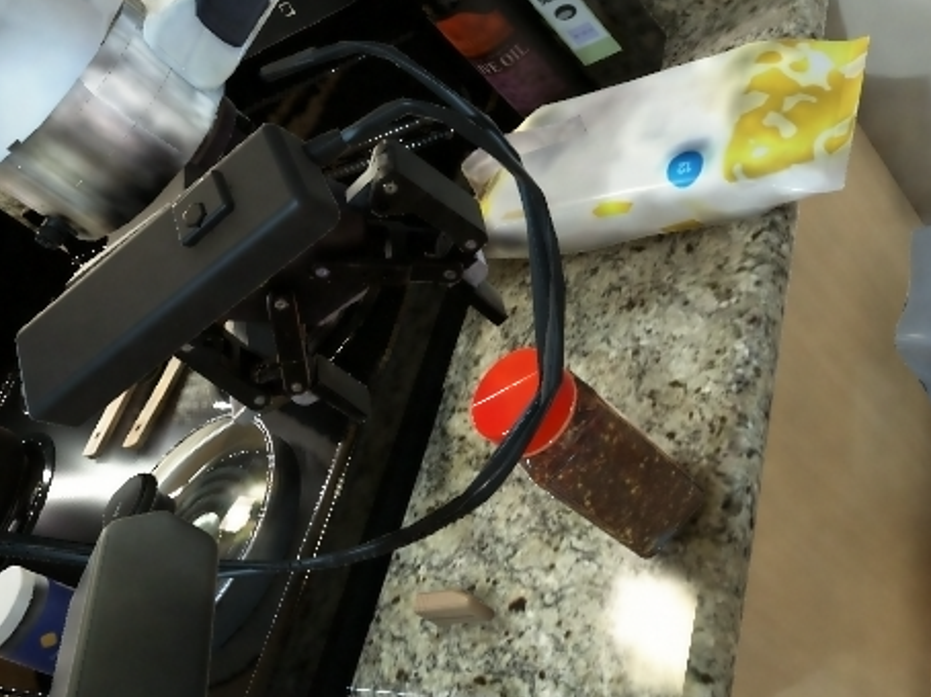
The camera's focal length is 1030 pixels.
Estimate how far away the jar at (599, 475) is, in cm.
57.4
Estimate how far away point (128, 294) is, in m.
0.350
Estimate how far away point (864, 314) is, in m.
0.933
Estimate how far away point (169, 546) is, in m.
0.275
